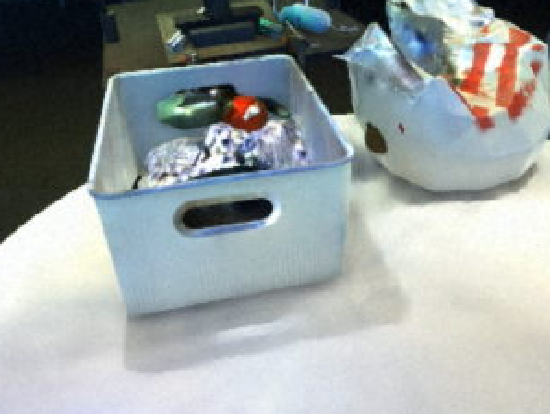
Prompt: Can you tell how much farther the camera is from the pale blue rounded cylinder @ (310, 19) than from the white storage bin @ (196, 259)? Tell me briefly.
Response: It's 61.5 centimeters deeper.

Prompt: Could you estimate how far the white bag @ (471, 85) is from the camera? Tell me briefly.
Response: I'd say 82.1 centimeters.

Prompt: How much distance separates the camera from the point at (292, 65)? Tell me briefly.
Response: That's 88.5 centimeters.

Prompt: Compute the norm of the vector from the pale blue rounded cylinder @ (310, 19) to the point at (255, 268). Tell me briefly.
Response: Straight line: 78.1 centimeters.

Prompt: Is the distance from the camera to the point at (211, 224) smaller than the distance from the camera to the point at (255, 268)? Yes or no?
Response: No

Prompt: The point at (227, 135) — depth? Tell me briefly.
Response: Roughly 85.9 centimeters from the viewpoint.

